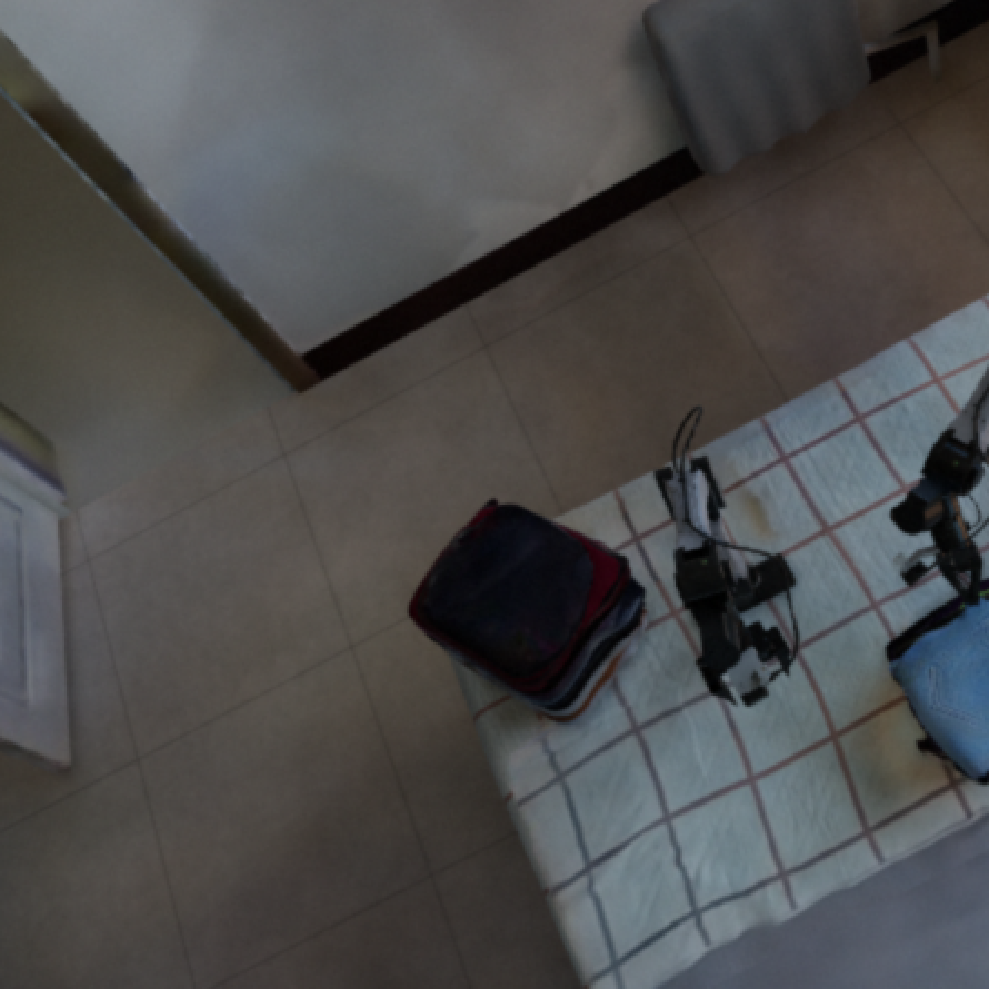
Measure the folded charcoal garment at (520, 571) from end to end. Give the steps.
True size ≈ 26.4 cm
Edge pixels: (472, 653), (551, 522)
Size in pixels = √((551 - 472)² + (653 - 522)²) = 153 px
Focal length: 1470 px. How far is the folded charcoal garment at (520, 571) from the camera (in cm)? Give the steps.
Depth = focal length · true size / size in pixels = 1470 · 26.4 / 153 = 253.6 cm
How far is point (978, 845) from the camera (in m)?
2.446
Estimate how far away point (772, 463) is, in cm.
284.7
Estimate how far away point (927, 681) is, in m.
2.411
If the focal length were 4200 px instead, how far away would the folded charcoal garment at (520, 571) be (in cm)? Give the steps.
Depth = focal length · true size / size in pixels = 4200 · 26.4 / 153 = 724.7 cm
